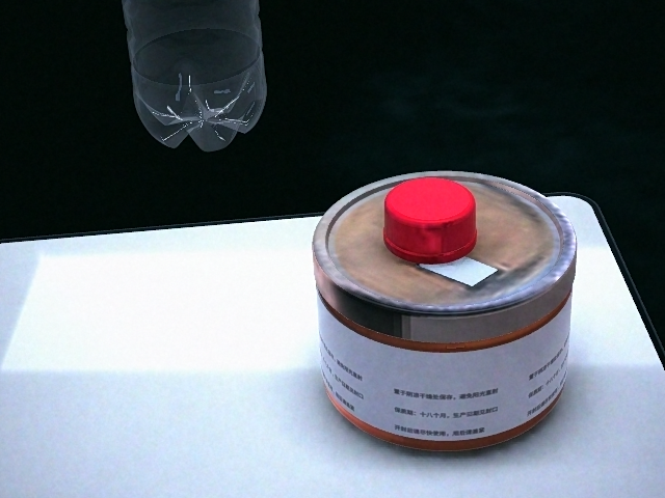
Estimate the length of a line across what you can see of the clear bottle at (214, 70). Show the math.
True size ≈ 5.9 cm
Edges: (132, 79), (263, 66)
Size in the image = √((263 − 132)² + (79 − 66)²) = 132 px
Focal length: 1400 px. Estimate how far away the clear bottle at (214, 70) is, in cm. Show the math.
Depth = focal length × true size ÷ size in the image = 1400 × 5.9 ÷ 132 = 62.6 cm
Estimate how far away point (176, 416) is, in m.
0.473
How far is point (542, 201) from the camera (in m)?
0.467
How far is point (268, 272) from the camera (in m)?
0.542
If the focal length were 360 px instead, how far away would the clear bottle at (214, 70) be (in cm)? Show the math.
Depth = focal length × true size ÷ size in the image = 360 × 5.9 ÷ 132 = 16.1 cm
